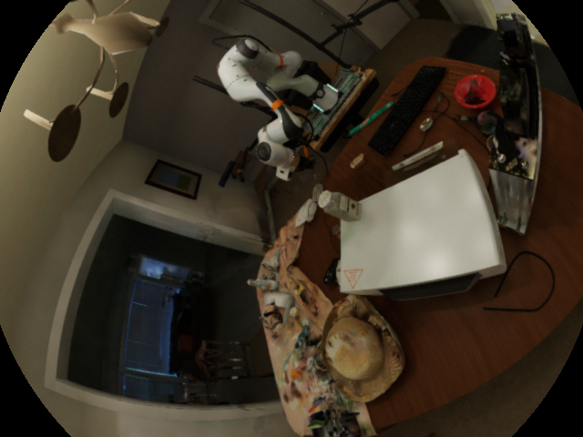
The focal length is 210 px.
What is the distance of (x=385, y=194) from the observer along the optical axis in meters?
0.442

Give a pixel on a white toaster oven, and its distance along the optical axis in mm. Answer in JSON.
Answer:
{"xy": [447, 199], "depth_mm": 312}

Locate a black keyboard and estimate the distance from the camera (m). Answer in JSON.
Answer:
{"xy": [414, 104], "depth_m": 0.618}

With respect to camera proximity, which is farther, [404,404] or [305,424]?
[305,424]

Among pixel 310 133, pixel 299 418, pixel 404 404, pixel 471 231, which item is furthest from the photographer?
pixel 310 133

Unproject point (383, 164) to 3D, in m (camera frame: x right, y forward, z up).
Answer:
(0.339, 0.718, 0.199)

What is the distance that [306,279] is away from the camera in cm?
86.9

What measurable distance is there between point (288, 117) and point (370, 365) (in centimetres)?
80.1

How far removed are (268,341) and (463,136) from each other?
1.200 metres

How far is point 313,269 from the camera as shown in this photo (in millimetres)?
877

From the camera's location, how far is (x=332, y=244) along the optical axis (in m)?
0.833

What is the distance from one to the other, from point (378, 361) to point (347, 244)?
1.065ft

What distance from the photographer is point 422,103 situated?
58.8 cm

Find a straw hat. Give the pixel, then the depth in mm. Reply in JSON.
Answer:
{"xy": [347, 347], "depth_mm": 464}

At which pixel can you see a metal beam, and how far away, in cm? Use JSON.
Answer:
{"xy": [521, 175], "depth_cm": 16.0}

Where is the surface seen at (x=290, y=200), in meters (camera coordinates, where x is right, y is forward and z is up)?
(-0.018, 2.862, 0.238)

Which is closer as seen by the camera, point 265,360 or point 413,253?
point 413,253

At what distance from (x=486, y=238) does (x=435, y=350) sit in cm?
33.6

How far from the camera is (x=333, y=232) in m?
0.829

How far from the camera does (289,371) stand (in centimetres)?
77.3

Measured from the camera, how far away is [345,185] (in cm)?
86.7
